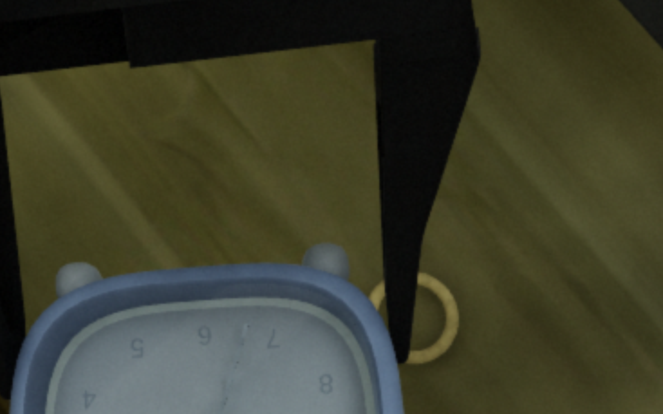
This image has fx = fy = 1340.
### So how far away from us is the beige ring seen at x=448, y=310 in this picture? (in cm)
About 57.3 centimetres

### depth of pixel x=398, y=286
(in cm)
About 29.7 centimetres

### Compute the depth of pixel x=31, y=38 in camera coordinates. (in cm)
About 31.6 centimetres

